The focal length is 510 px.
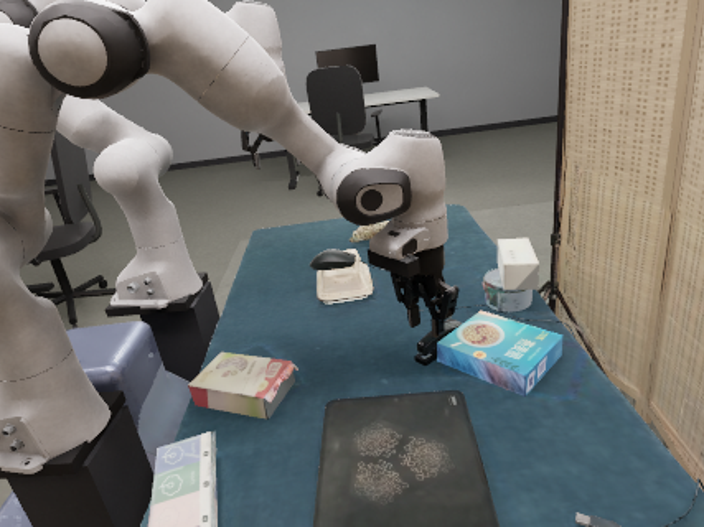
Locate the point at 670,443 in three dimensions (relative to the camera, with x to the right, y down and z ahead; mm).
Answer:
(969, 550, 1531)

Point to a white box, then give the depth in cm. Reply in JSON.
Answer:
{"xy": [515, 257], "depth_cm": 100.8}

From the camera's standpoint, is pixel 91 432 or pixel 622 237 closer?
pixel 91 432

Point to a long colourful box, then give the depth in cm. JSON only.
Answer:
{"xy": [183, 481], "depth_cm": 66.2}

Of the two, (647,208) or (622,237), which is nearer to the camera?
(647,208)

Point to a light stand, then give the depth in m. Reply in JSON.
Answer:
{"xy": [551, 292], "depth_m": 1.886}

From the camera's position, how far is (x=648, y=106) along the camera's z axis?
4.678 feet

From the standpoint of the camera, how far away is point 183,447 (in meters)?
0.721

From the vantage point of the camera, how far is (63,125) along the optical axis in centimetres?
108.4

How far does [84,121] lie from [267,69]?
0.641 m

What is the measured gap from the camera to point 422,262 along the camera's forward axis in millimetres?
802

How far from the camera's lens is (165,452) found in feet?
2.352

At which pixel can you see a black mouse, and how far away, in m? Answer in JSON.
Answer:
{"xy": [347, 257], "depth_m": 1.174}

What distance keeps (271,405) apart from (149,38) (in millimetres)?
562

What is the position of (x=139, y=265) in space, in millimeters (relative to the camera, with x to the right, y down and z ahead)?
(-511, 6, 1219)

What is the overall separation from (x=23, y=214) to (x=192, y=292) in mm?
571

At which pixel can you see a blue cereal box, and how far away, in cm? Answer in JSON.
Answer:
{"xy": [518, 353], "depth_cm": 83.7}

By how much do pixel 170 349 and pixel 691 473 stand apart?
4.820 ft

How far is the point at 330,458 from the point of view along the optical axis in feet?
2.392

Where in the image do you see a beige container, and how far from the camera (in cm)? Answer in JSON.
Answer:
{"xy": [348, 284], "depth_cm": 115.3}

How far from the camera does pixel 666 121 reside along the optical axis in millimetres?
1381

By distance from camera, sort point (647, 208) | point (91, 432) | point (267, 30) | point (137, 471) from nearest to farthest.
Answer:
point (91, 432), point (137, 471), point (267, 30), point (647, 208)

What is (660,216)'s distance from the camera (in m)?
1.470
